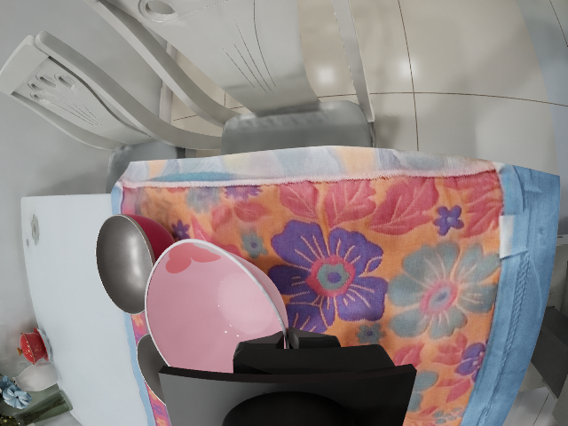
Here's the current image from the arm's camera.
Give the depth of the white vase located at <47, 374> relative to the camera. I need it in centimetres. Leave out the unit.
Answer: 54.9
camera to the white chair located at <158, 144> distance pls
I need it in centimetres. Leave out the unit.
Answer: 74.2
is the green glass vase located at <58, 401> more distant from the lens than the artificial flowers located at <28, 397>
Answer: yes
